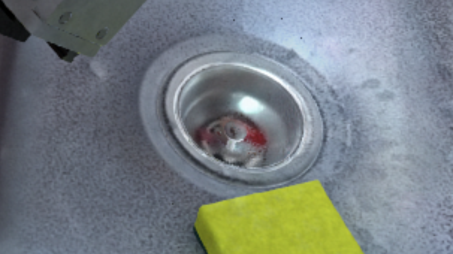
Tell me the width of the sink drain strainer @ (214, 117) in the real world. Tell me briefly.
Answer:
Best guess: 7.6 cm.
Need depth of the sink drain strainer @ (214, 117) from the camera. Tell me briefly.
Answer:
The sink drain strainer @ (214, 117) sits about 84.5 cm away.
